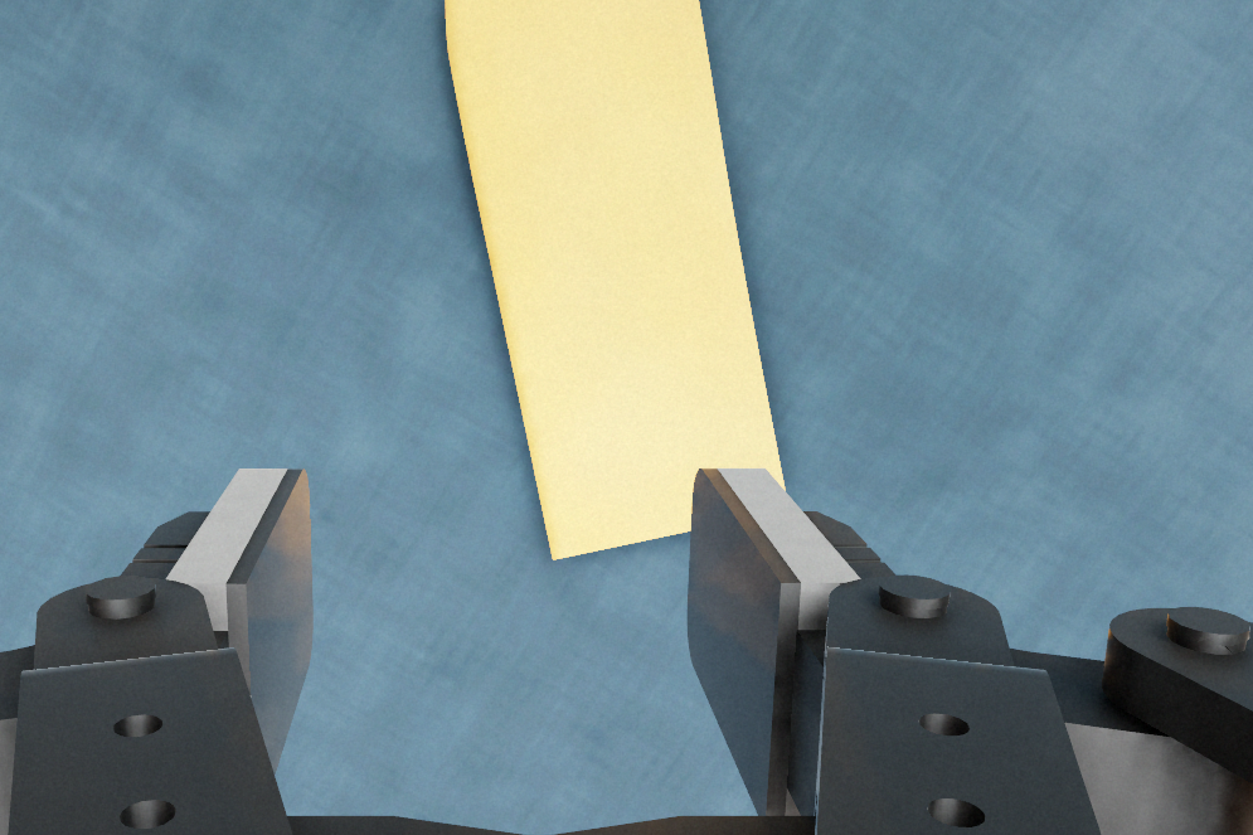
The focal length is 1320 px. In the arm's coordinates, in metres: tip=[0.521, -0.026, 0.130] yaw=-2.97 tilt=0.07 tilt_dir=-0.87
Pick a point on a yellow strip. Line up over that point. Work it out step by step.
Yellow strip: at (577, 67)
Where the gripper would land: (505, 404)
Error right in the picture: about 0.011 m
Error up in the picture: about 0.060 m
Picture right, in the arm's axes = (cos(yaw), sin(yaw)) = (cos(-2.97), sin(-2.97)) = (-0.985, -0.171)
Picture up, in the arm's axes = (-sin(yaw), cos(yaw)) = (0.171, -0.985)
Move = error right * picture right + error up * picture up = 0.011 * (-0.985, -0.171) + 0.060 * (0.171, -0.985) = (-0.001, -0.061) m
Target = tip + move = (0.521, -0.026) + (-0.001, -0.061) = (0.520, -0.087) m
Length of the move = sqrt((-0.001)^2 + (-0.061)^2) = 0.061 m
Lined up before the move (within 0.02 m)? 0.061 >= 0.02, so no
